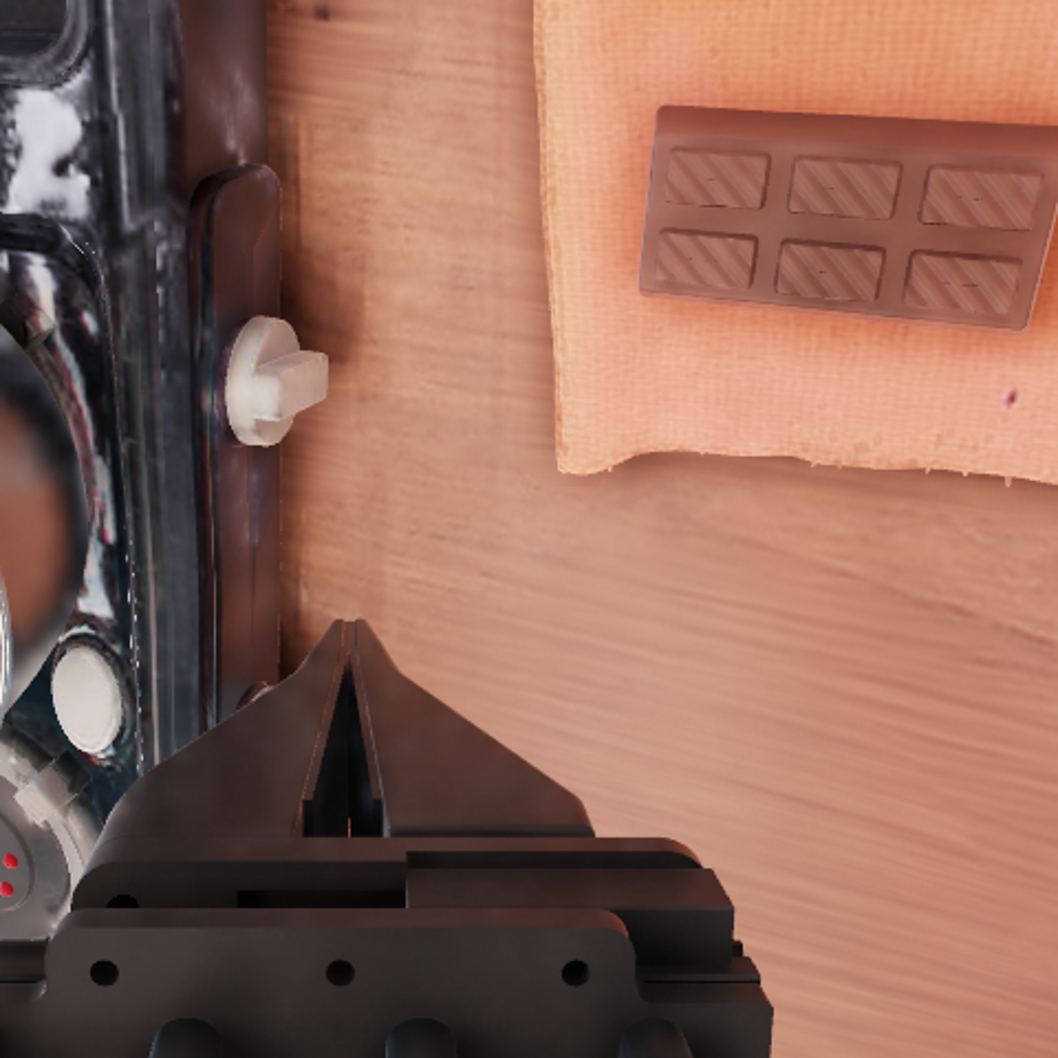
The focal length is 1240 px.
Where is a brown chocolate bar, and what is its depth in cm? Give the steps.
Position in the image: (904, 219)
Edge pixels: (648, 191), (1051, 231)
Apparent span = √((1051 − 648)² + (231 − 191)²) = 405 px
True span ≈ 6.4 cm
Depth = focal length × true span / apparent span = 1240 × 6.4 / 405 = 19.6 cm
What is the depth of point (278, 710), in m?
0.155
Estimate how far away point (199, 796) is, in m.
0.130
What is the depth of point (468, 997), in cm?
10.6
